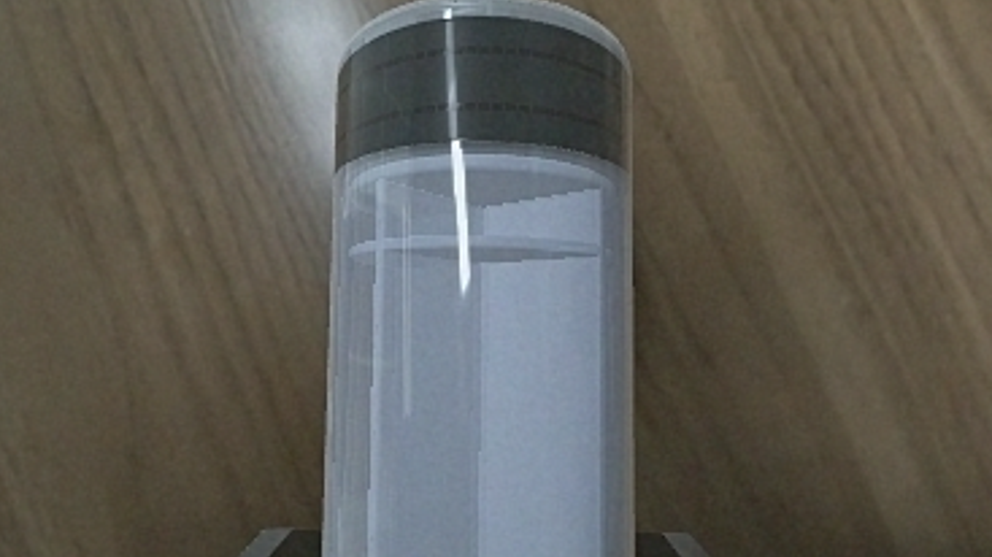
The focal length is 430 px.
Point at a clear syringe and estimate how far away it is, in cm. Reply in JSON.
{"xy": [414, 536], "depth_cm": 4.7}
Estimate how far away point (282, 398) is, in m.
0.11
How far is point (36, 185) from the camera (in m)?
0.11
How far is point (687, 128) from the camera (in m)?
0.11
